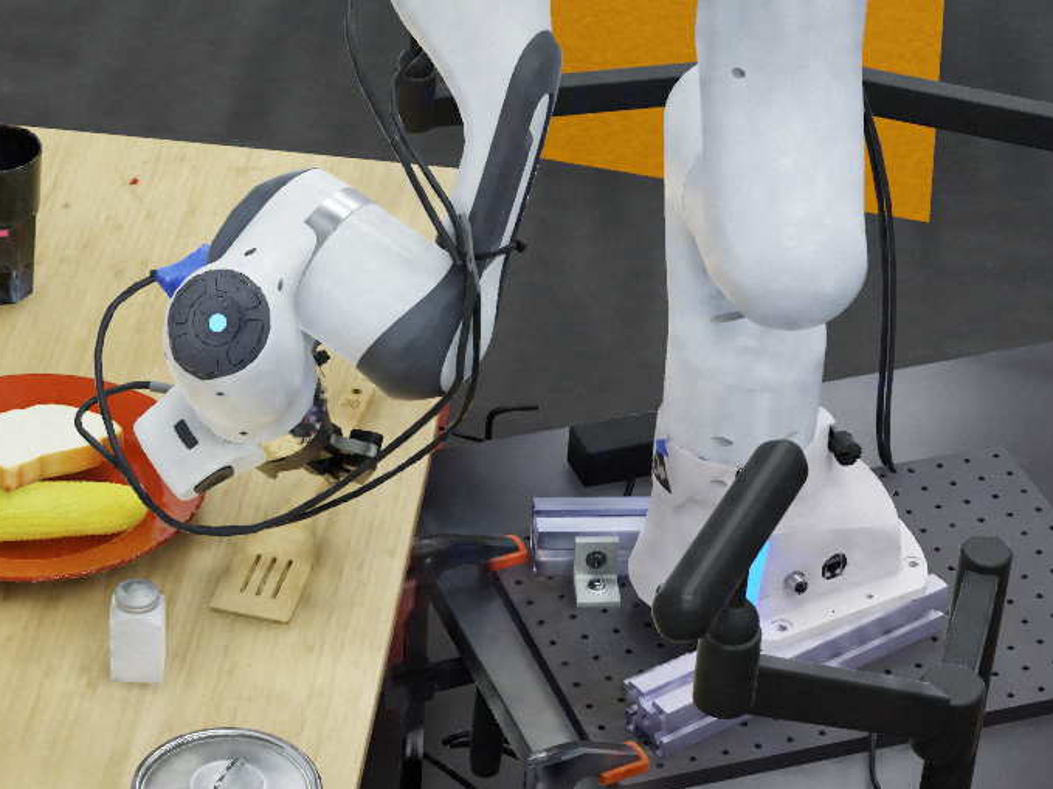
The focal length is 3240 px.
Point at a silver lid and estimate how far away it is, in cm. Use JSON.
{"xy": [200, 783], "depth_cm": 207.0}
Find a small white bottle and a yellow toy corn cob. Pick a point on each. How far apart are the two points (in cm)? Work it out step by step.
Small white bottle: at (148, 622), depth ≈ 220.0 cm
Yellow toy corn cob: at (8, 512), depth ≈ 231.8 cm
Offset in the image plane ≈ 13.7 cm
Depth offset = 231.8 - 220.0 = 11.8 cm
Distance = sqrt(offset in the image plane^2 + depth offset^2) = sqrt(13.7^2 + 11.8^2) = 18.1 cm
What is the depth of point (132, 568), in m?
2.33
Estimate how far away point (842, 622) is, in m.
2.37
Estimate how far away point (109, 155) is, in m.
2.79
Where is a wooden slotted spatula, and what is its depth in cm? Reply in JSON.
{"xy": [273, 544], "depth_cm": 235.3}
